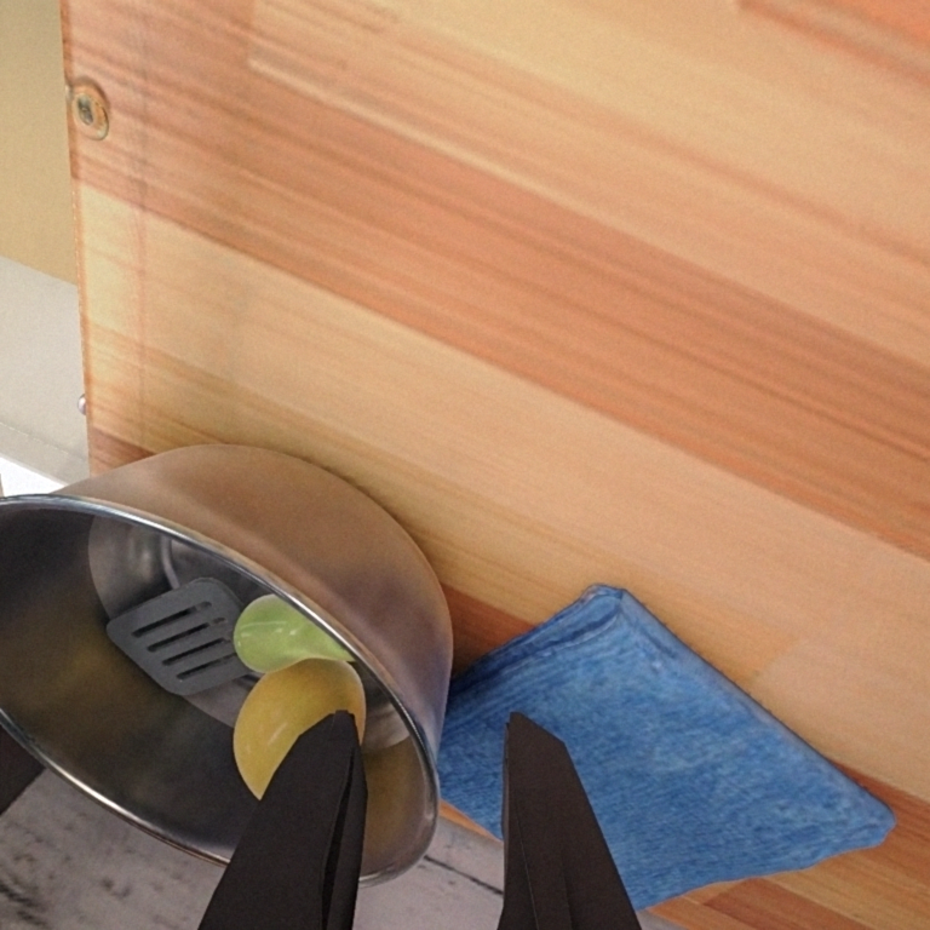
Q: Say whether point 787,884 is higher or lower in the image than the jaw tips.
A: lower
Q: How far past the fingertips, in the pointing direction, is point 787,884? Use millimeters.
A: 13 mm
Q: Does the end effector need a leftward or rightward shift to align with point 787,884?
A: right
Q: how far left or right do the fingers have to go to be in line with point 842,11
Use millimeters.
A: right: 55 mm
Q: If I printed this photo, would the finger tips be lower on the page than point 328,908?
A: no
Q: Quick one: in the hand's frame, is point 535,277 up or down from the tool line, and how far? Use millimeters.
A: up: 87 mm
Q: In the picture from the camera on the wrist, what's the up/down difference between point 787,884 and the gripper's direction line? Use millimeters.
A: down: 90 mm
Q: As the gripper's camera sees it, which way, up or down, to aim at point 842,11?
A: up
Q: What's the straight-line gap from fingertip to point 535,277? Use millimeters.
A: 95 mm
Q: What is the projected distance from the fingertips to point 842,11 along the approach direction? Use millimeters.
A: 25 mm
